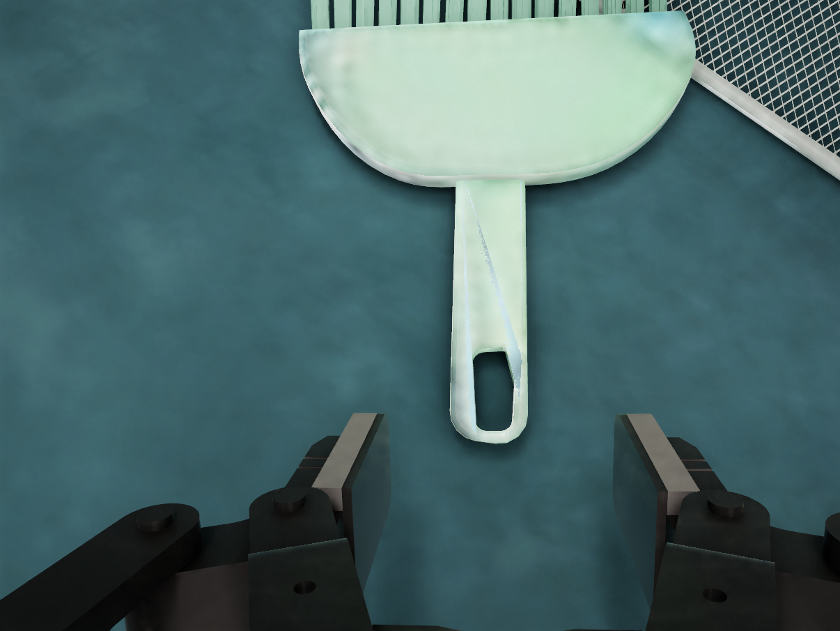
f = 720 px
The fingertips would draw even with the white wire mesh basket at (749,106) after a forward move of 9.4 centimeters.
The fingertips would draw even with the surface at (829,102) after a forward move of 10.0 centimeters.
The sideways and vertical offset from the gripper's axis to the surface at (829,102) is 10.1 centimeters to the right and 7.8 centimeters up.
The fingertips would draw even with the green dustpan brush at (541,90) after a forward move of 8.5 centimeters.
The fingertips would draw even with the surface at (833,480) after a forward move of 5.7 centimeters.
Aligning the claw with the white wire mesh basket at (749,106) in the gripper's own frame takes 7.5 centimeters to the right and 7.6 centimeters up.
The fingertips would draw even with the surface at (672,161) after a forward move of 9.3 centimeters.
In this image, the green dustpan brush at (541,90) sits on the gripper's right.
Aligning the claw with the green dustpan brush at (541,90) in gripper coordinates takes 1.2 centimeters to the right and 8.0 centimeters up.
